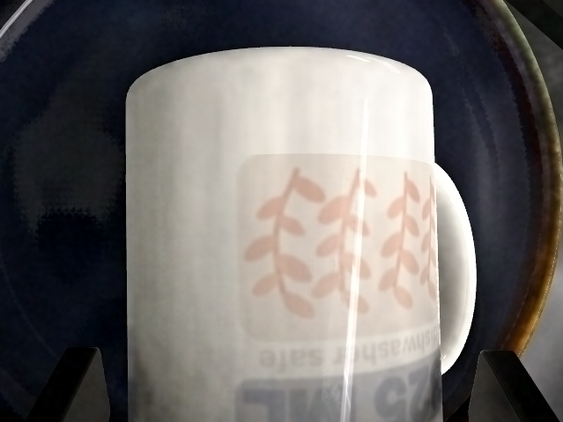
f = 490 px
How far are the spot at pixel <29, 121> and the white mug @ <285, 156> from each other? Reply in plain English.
Estimated: 115 mm.
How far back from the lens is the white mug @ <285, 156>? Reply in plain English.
It's about 94 mm away.
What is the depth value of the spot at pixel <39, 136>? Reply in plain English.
The spot at pixel <39, 136> sits about 167 mm away.
